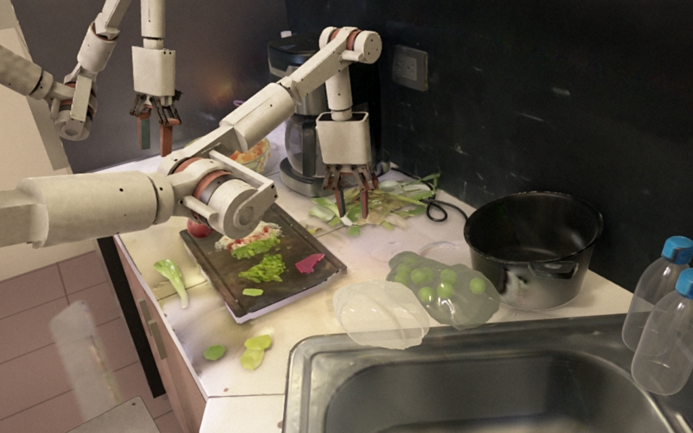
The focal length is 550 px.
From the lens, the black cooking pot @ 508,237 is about 967mm away.
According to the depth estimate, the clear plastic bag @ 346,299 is 806mm from the camera.
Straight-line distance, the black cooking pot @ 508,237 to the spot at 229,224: 539mm.
